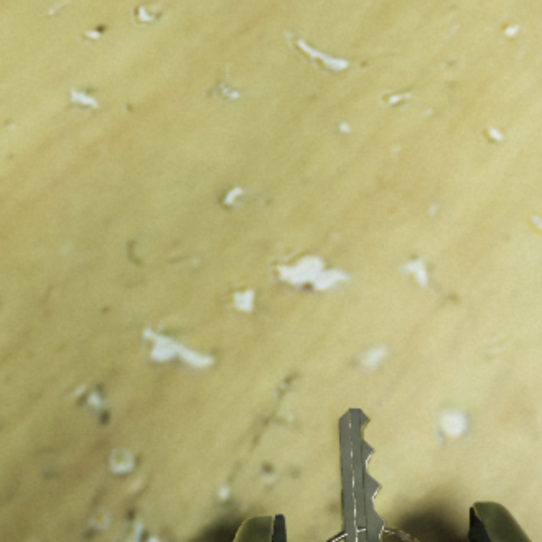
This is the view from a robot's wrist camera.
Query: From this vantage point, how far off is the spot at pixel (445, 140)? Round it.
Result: The spot at pixel (445, 140) sits about 13 centimetres away.
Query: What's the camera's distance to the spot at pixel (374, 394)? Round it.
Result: It's about 12 centimetres away.
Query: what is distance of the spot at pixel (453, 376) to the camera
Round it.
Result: I'd say 12 centimetres.
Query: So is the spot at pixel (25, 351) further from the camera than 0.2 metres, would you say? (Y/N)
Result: N
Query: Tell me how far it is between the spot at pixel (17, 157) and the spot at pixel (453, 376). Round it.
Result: About 9 centimetres.
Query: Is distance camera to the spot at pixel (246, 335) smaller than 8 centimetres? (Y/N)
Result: N
